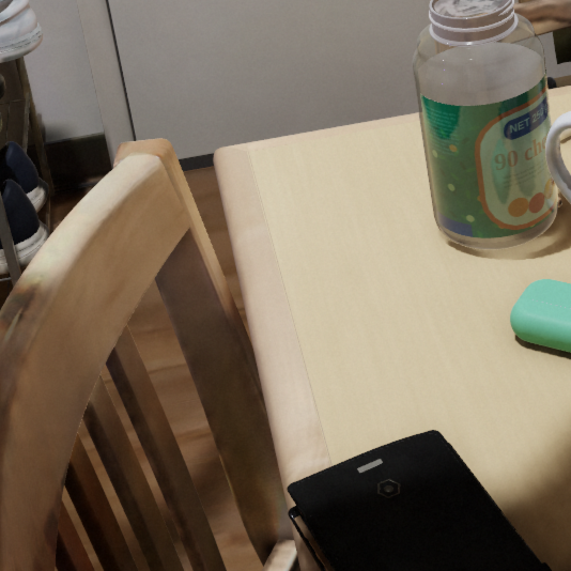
<question>How far into the scene is the clear bottle at <489, 103>, counting from the camera?</question>
<answer>It's roughly 76.2 centimeters from the lens.</answer>
<question>distance from the clear bottle at <489, 103> to the chair at <28, 387>?</question>
<answer>Best guess: 30.9 centimeters.</answer>
<question>Estimate the camera's range to the chair at <28, 387>.</question>
<answer>About 62.6 centimeters from the camera.</answer>
